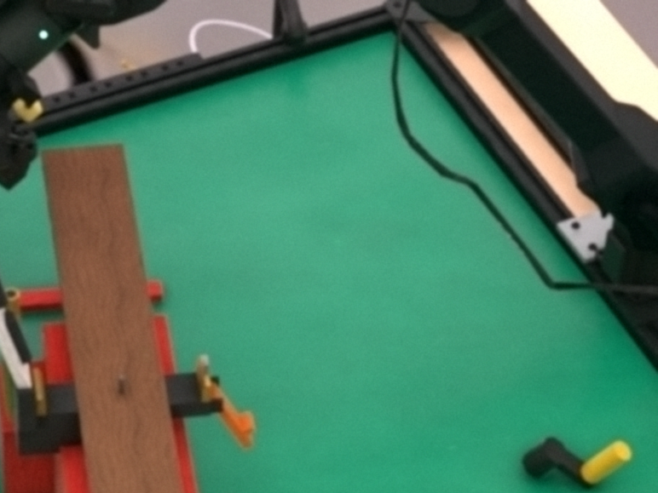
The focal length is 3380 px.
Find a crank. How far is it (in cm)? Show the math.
Position in the image: (591, 472)
Edge pixels: (521, 459), (618, 467)
Size in the image = √((618 - 521)² + (467 - 459)²) = 97 px
Real size ≈ 7.4 cm
Depth = focal length · real size / size in the image = 3380 · 7.4 / 97 = 257.9 cm
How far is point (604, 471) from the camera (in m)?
2.52
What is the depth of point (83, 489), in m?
2.40
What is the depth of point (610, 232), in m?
2.63
